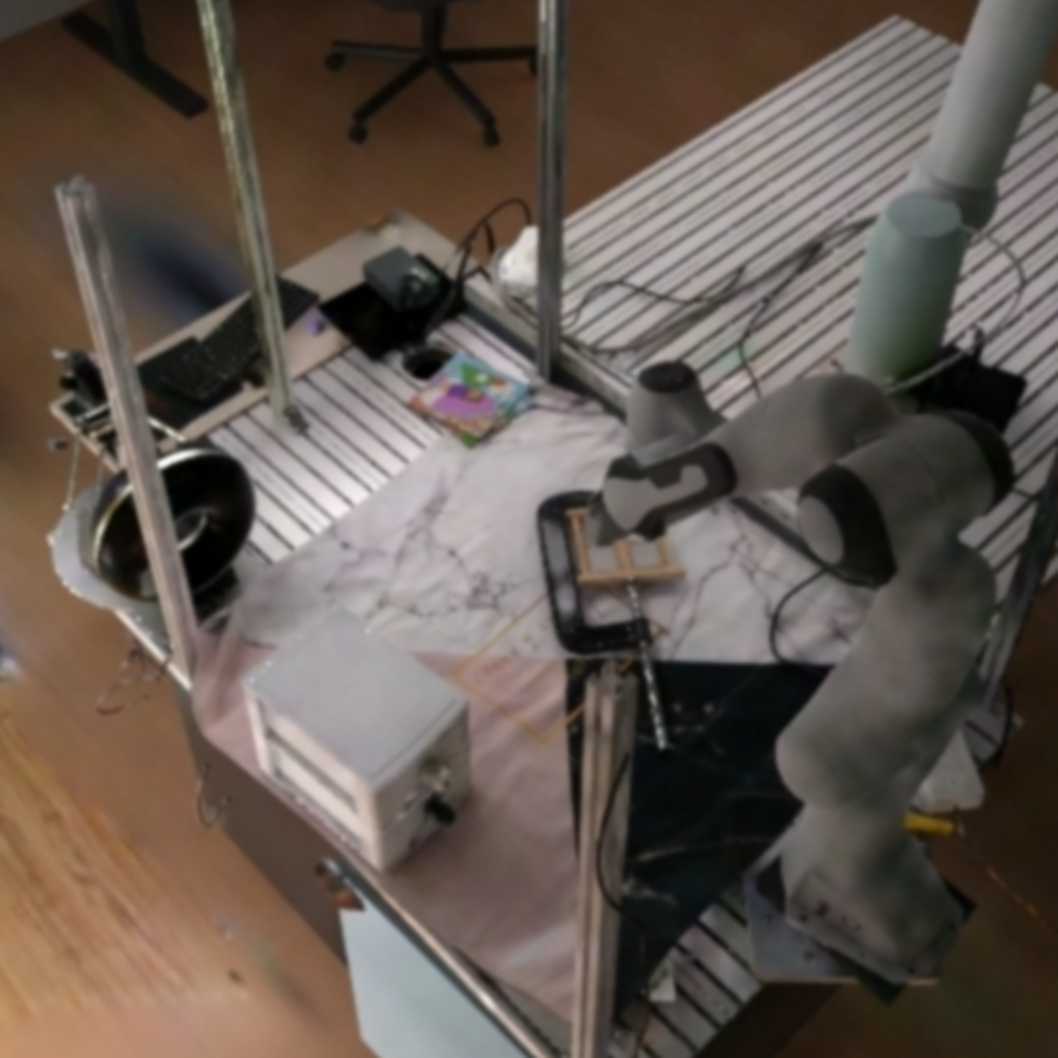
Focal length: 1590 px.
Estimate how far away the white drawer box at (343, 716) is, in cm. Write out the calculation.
Real span ≈ 30.0 cm
Edge pixels: (272, 655), (454, 811)
Span in the image = sqrt((454 - 272)^2 + (811 - 655)^2) = 240 px
Distance = focal length * real span / span in the image = 1590 * 30.0 / 240 = 198.8 cm
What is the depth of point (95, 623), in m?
3.225
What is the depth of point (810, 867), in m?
1.861
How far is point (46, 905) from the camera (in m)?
2.793
